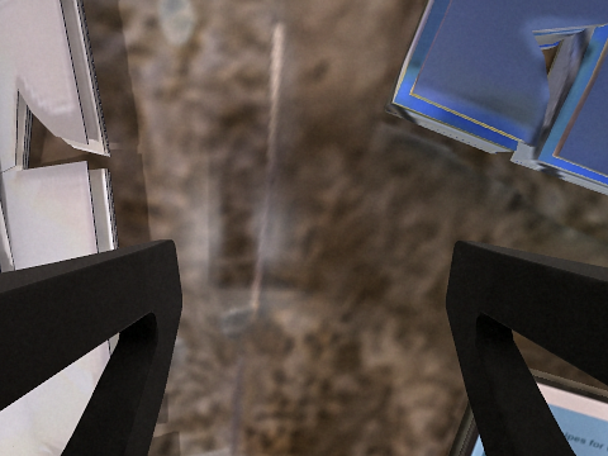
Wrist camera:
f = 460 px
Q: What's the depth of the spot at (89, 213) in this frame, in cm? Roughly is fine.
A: 15 centimeters
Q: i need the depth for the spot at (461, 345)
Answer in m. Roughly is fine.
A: 0.08 meters
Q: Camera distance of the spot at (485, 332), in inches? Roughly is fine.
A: 3 inches
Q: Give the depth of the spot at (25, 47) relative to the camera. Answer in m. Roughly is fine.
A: 0.15 meters
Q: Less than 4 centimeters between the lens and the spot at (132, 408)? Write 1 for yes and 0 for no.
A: 0
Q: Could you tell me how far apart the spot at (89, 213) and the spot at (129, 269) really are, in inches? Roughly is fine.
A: 4 inches
